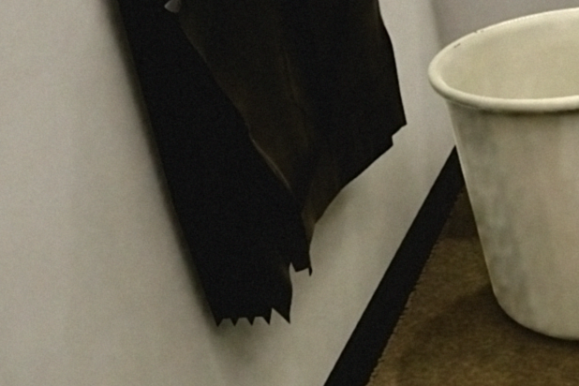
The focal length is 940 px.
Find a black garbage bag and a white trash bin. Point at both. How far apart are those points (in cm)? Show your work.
Black garbage bag: pixel (281, 7), depth ≈ 65.5 cm
White trash bin: pixel (559, 85), depth ≈ 101.4 cm
Offset across the image ≈ 26.9 cm
Depth offset = 101.4 − 65.5 = 35.9 cm
Straight-line distance = √(offset across the image² + depth offset²) = √(26.9² + 35.9²) = 44.9 cm
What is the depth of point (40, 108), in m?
0.503
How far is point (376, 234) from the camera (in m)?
0.953
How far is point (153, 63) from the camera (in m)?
0.568
